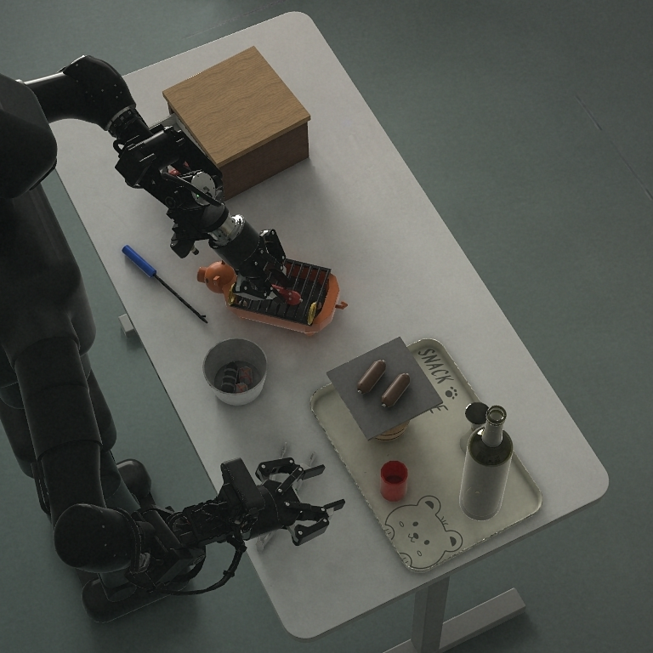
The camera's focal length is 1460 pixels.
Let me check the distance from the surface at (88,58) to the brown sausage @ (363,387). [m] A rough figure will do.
0.7
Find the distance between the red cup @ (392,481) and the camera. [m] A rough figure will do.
2.4
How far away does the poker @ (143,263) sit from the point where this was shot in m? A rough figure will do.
2.7
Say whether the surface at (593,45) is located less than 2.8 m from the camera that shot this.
No
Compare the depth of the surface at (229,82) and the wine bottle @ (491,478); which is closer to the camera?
wine bottle @ (491,478)
